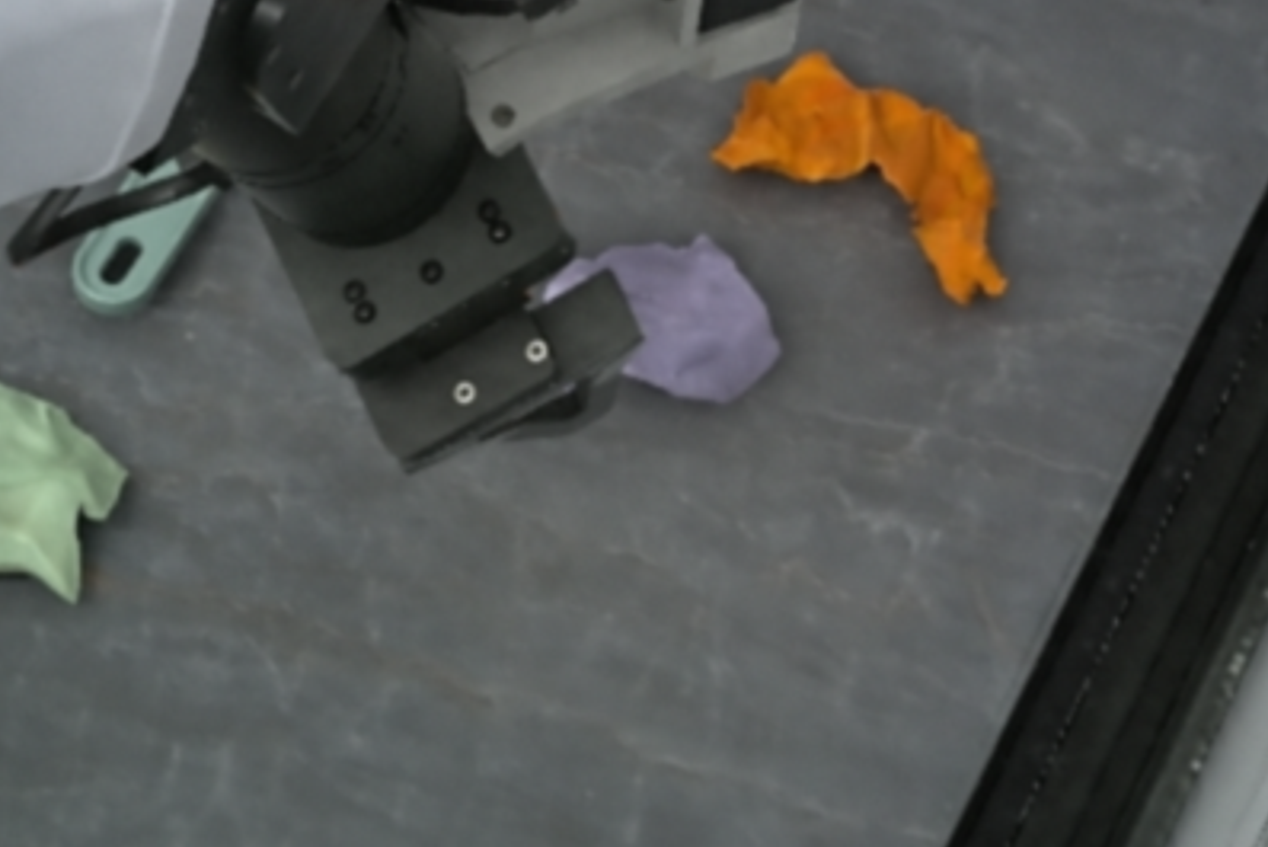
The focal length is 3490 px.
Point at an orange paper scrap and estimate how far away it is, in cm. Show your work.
Position in the image: (790, 135)
Opposite edges: (747, 89), (984, 226)
Apparent span = sqrt((984 - 747)**2 + (226 - 89)**2) = 274 px
Actual span ~ 8.3 cm
Distance = focal length * actual span / apparent span = 3490 * 8.3 / 274 = 105.7 cm
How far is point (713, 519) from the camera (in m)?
0.996
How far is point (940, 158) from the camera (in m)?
1.050
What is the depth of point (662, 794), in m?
0.954
